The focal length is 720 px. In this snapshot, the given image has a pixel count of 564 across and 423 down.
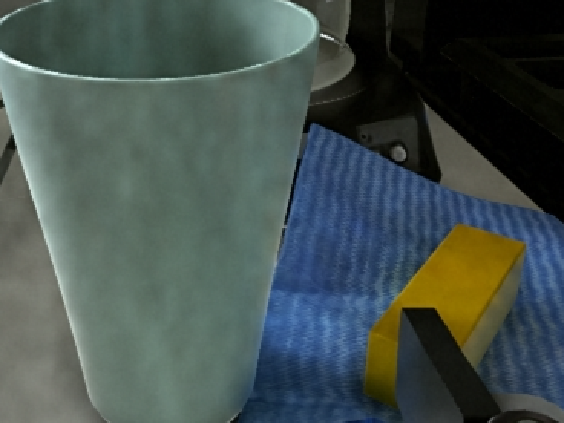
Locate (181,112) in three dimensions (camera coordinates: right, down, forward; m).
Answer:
(-0.022, -0.022, 0.159)

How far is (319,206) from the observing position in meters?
0.310

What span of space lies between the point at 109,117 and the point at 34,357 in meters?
0.137

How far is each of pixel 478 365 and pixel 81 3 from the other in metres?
0.184

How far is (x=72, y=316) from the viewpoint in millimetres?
214

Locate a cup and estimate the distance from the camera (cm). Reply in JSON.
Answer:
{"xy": [154, 196], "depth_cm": 17.1}

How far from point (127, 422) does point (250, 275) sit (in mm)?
66

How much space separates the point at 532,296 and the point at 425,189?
68 millimetres

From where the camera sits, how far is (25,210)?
1.135 feet

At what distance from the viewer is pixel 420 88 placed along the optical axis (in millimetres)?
518

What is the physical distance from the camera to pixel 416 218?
0.327m

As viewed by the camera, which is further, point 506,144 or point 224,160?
point 506,144

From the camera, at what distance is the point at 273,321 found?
0.279m

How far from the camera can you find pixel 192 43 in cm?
23.4

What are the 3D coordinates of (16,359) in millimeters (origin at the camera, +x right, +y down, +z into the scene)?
(-96, 53, 260)

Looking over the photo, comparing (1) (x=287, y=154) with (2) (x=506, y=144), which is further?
(2) (x=506, y=144)

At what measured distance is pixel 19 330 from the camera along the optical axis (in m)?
0.273

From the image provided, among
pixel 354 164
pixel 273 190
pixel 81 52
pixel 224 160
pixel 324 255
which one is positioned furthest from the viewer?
pixel 354 164
